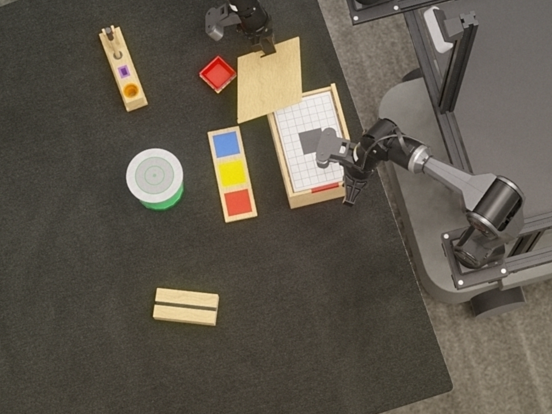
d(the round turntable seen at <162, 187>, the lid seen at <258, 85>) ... 0.3 meters
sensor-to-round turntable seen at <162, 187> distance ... 2.7 meters
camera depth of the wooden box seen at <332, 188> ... 2.7 meters
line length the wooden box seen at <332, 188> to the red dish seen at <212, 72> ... 0.4 meters
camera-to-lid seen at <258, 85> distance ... 2.7 meters
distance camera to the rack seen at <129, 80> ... 2.8 meters
